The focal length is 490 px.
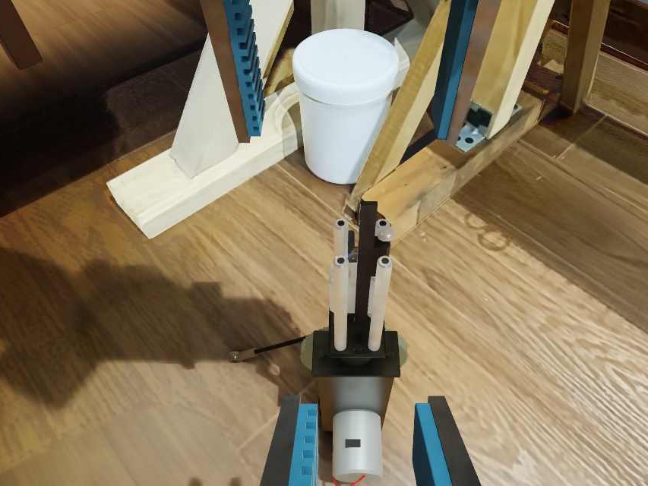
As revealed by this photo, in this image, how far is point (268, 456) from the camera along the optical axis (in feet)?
0.291

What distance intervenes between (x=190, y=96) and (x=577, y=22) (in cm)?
46.7

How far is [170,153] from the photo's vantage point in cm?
61.5

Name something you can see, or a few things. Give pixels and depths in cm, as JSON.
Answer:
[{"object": "tufting gun", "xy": [353, 376], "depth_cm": 33.7}]

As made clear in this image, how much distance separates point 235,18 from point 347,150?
1.517 feet

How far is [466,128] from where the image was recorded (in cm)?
61.0

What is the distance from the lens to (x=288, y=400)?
0.104m

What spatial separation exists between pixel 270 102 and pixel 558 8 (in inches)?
22.30

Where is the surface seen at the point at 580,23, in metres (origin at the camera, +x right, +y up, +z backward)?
(0.303, 0.259, -0.563)

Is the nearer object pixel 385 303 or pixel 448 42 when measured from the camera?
pixel 448 42

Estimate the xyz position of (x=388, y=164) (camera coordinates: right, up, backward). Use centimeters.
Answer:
(7.4, 9.0, -55.3)

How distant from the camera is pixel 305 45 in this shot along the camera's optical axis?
0.559 m

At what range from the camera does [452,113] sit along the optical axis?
14.5 centimetres

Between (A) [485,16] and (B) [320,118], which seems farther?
(B) [320,118]

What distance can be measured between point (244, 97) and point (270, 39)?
447 millimetres

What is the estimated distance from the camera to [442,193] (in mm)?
585

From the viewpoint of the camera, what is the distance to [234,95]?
0.468 ft

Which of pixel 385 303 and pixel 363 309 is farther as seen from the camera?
pixel 363 309
